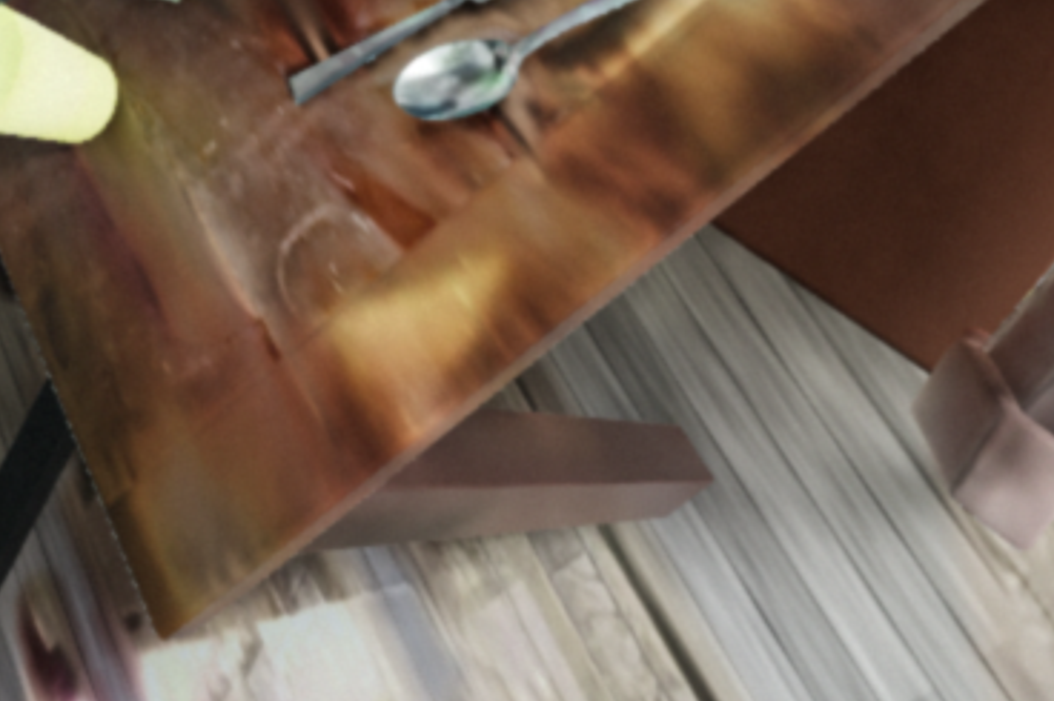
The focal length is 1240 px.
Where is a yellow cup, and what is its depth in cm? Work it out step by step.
Pixel: (18, 87)
Opposite edges: (16, 134), (34, 23)
Span in the image = sqrt((34 - 16)**2 + (134 - 23)**2) = 112 px
Real span ~ 6.8 cm
Depth = focal length * real span / span in the image = 1240 * 6.8 / 112 = 75.3 cm
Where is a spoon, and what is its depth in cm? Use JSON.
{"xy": [468, 72], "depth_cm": 68.7}
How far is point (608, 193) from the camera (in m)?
0.645
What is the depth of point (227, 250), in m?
0.741
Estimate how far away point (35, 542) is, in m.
1.746
